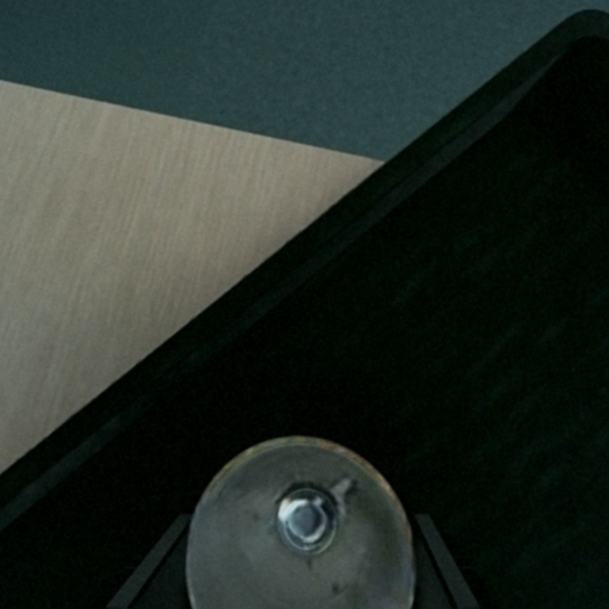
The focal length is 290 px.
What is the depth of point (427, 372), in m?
0.13
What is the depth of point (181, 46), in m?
1.21
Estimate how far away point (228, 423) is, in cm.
13.1
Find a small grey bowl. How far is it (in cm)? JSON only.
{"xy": [330, 544], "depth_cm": 11.3}
